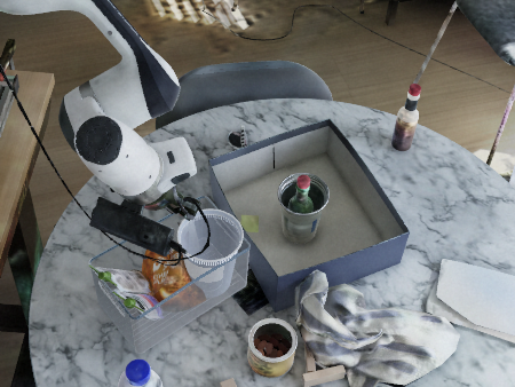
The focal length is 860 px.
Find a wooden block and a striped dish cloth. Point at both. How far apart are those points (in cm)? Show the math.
Wooden block: pixel (334, 371), depth ≈ 150.7 cm
Striped dish cloth: pixel (333, 341), depth ≈ 151.9 cm
Gap across the image ≈ 5.0 cm
Depth gap = 151.9 − 150.7 = 1.2 cm
Straight-line distance = √(gap across the image² + depth gap²) = √(5.0² + 1.2²) = 5.1 cm
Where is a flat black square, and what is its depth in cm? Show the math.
Pixel: (251, 300)
Edge pixels: (234, 300), (258, 284)
Apparent size = √((258 − 234)² + (300 − 284)²) = 29 px
Actual size ≈ 5.6 cm
Depth = focal length × actual size / apparent size = 860 × 5.6 / 29 = 166.1 cm
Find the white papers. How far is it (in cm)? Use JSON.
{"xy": [509, 313], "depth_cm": 162.9}
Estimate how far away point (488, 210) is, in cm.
180.7
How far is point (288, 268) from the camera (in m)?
1.669
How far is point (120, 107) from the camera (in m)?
1.269
